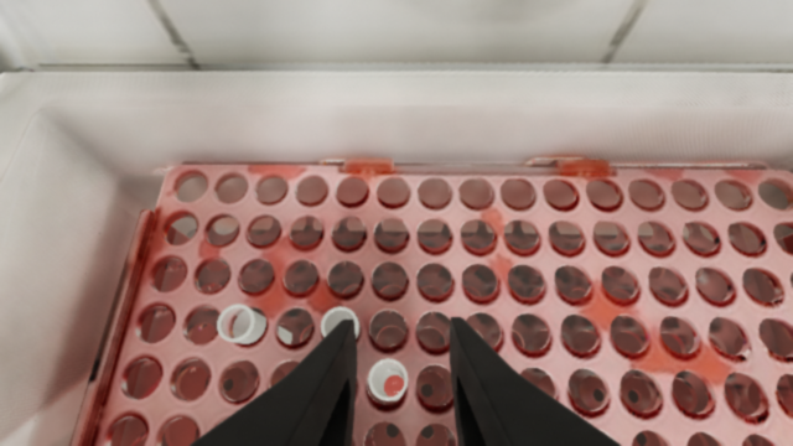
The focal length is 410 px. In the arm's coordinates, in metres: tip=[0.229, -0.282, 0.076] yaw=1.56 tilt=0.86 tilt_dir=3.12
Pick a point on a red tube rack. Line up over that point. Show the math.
Red tube rack: at (127, 309)
Where the gripper would land: (403, 349)
Error right in the image ≈ -0.095 m
Error up in the image ≈ 0.015 m
Image right, in the arm's axes = (cos(yaw), sin(yaw)) = (cos(1.56), sin(1.56)) = (0.011, 1.000)
Image up, in the arm's axes = (-sin(yaw), cos(yaw)) = (-1.000, 0.011)
Move = error right × image right + error up × image up = -0.095 × (0.011, 1.000) + 0.015 × (-1.000, 0.011) = (-0.016, -0.095) m
Target = tip + move = (0.229, -0.282) + (-0.016, -0.095) = (0.213, -0.377) m
Distance to move = √((-0.016)² + (-0.095)²) = 0.096 m
Lined up to begin with (within 0.02 m)? 0.096 ≥ 0.02, so no
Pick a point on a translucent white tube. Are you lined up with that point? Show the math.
Translucent white tube: at (244, 319)
Where the gripper would land: (403, 349)
Error right in the image ≈ -0.057 m
Error up in the image ≈ 0.012 m
Image right, in the arm's axes = (cos(yaw), sin(yaw)) = (cos(1.56), sin(1.56)) = (0.011, 1.000)
Image up, in the arm's axes = (-sin(yaw), cos(yaw)) = (-1.000, 0.011)
Move = error right × image right + error up × image up = -0.057 × (0.011, 1.000) + 0.012 × (-1.000, 0.011) = (-0.013, -0.057) m
Target = tip + move = (0.229, -0.282) + (-0.013, -0.057) = (0.216, -0.339) m
Distance to move = √((-0.013)² + (-0.057)²) = 0.058 m
Lined up (within 0.02 m)? 0.058 ≥ 0.02, so no
